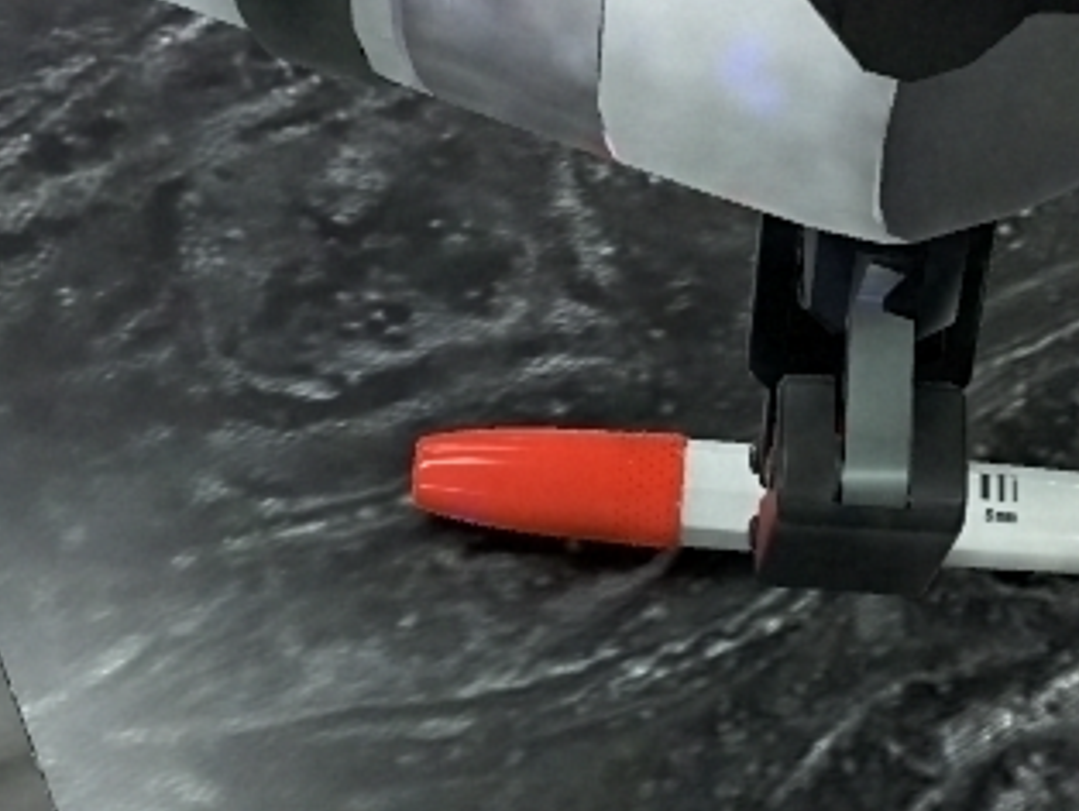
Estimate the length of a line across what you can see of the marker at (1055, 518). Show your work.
True span ≈ 1.9 cm
Endpoints: (1052, 570), (1058, 470)
Span in pixels = √((1058 - 1052)² + (570 - 470)²) = 100 px
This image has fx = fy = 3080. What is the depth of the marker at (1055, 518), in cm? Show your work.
Distance = focal length × true span / span in pixels = 3080 × 1.9 / 100 = 58.5 cm
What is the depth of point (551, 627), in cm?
57.5
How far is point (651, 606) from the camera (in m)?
0.576
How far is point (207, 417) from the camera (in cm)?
60.4
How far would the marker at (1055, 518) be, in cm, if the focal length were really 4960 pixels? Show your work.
Distance = focal length × true span / span in pixels = 4960 × 1.9 / 100 = 94.2 cm
